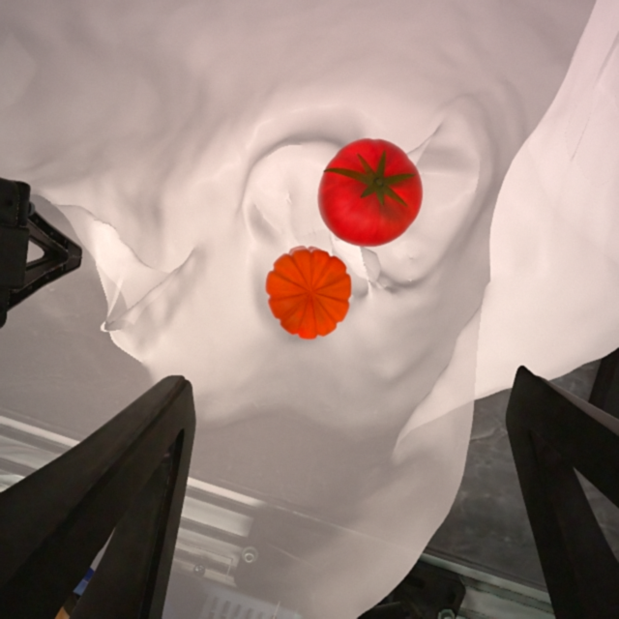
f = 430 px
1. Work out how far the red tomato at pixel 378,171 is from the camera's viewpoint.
30.1cm
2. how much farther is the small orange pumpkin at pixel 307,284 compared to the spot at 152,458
23.9cm
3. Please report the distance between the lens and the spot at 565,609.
7.9cm
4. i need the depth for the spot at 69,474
6.0cm
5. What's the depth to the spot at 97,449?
6.7cm
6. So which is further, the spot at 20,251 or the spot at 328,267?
the spot at 328,267
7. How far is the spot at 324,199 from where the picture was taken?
31.1cm
